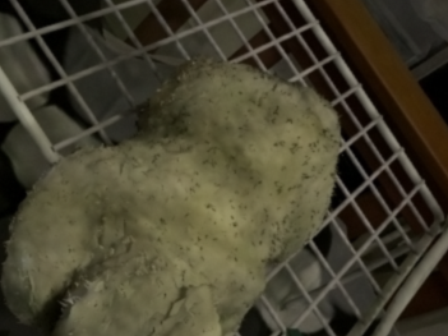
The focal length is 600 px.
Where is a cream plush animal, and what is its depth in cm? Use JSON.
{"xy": [203, 226], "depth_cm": 20.3}
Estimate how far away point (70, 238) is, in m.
0.210
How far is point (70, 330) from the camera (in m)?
0.184
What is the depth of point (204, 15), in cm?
157.6
